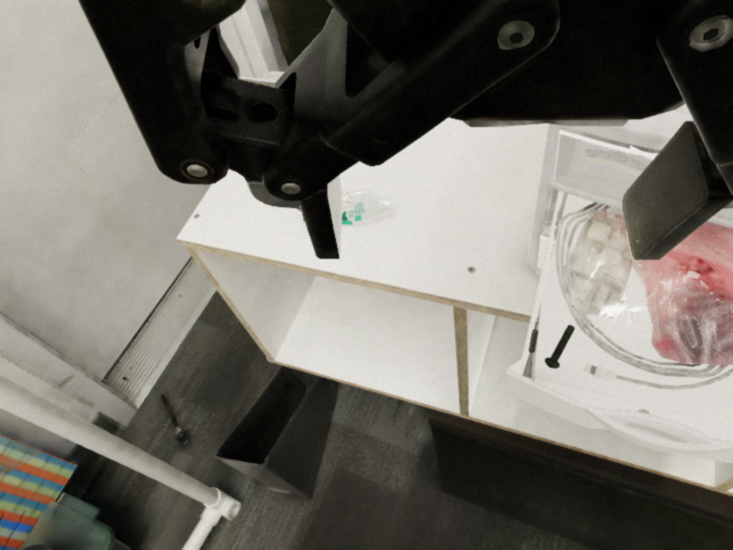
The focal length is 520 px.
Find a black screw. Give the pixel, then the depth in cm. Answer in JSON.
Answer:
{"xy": [558, 352], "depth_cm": 34.1}

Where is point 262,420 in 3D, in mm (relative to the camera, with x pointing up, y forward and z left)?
(-306, 1091, 217)

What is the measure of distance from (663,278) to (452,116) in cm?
30.7

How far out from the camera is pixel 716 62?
73 millimetres

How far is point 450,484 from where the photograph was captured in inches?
40.23

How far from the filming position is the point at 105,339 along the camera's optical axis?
4.483 ft

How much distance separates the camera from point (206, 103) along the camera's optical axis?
10.5cm

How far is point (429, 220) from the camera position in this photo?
1.665 feet

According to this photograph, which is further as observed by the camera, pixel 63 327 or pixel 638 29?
pixel 63 327

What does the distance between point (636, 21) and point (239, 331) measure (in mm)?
1427

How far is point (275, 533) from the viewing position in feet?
3.708

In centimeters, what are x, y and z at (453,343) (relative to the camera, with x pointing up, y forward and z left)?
(-10.0, 75.9, -12.8)

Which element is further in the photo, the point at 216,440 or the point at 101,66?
the point at 216,440

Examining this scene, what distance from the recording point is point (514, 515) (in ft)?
3.385

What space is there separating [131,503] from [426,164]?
1.117 meters

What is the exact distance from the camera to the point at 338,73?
0.094 meters

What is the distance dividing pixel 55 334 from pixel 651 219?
4.466 ft

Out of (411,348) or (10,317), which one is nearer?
(411,348)
